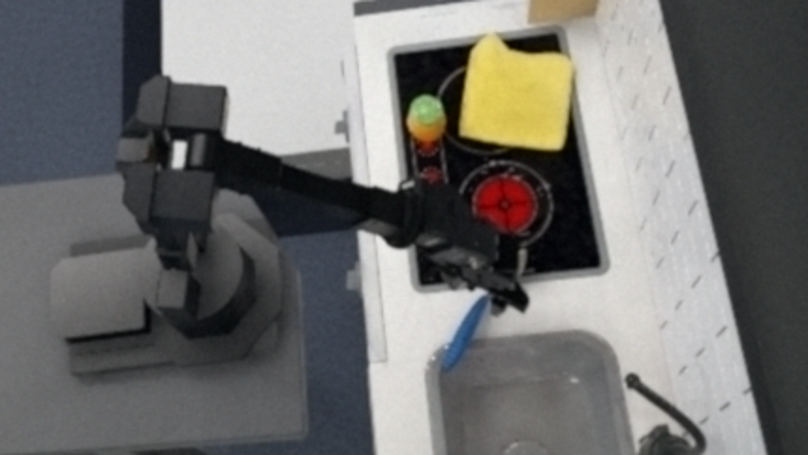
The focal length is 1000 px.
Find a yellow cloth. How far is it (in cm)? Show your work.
Pixel: (528, 96)
Endpoints: (466, 84), (569, 98)
Size in pixels = √((569 − 466)² + (98 − 84)²) = 104 px
True size ≈ 11.1 cm
Distance from the camera = focal length × true size ÷ size in pixels = 1000 × 11.1 ÷ 104 = 106.7 cm
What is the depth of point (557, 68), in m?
1.092
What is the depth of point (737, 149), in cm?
67.2
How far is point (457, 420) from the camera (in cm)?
101.1
